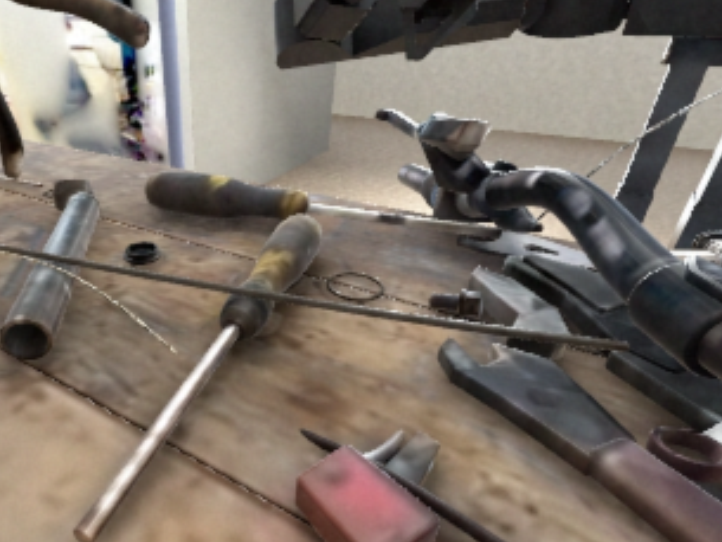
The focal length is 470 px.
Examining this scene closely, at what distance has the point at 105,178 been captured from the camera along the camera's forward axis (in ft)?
1.343

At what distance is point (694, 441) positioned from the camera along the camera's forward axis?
0.199m

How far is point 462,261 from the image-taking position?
1.085ft

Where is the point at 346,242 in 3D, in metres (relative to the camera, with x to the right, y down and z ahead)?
(-0.019, -0.020, 0.337)

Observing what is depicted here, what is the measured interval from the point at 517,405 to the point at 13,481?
0.605 feet

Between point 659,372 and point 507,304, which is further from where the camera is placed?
point 507,304

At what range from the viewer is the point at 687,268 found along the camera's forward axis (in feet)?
0.721

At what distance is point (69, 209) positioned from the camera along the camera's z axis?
27.7 centimetres

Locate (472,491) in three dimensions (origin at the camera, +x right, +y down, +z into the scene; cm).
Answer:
(3.1, 7.3, 17.1)

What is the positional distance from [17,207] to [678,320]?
16.50 inches

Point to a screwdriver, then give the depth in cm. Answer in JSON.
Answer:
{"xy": [216, 190], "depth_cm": 32.7}

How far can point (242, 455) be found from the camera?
162 mm

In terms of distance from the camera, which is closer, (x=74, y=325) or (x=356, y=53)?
(x=74, y=325)

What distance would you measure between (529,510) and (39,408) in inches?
7.05

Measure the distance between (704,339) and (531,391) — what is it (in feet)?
0.183

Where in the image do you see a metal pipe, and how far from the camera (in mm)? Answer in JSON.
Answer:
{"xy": [48, 308], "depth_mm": 184}

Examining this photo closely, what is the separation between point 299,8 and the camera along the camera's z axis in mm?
639

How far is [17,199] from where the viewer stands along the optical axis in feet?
1.114

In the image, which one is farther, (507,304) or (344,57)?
(344,57)
